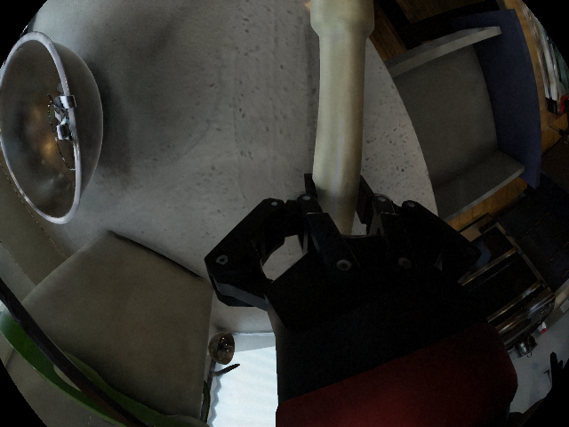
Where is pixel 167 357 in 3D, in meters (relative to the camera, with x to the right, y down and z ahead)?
(-0.117, 0.144, 0.165)

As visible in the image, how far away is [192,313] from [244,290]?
0.644 feet

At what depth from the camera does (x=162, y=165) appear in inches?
7.63

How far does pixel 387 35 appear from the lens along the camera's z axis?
724mm

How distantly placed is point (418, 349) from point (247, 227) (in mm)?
86

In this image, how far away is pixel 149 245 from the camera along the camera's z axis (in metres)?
0.26

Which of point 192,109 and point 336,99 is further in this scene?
point 192,109

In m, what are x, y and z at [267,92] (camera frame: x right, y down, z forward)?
(-0.014, -0.095, 0.156)

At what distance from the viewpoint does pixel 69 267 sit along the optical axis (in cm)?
16.6

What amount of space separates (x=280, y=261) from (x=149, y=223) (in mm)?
169

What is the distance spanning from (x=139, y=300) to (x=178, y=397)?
0.11 metres

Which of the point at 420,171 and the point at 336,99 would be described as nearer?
the point at 336,99

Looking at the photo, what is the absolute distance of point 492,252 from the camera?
38.46 inches

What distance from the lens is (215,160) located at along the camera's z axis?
0.19 meters

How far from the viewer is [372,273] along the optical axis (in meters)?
0.08

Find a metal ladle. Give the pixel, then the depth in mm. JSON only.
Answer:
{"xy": [219, 354], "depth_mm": 370}

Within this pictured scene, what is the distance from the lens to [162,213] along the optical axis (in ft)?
0.74

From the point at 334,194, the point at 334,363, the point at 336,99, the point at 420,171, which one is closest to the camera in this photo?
the point at 334,363
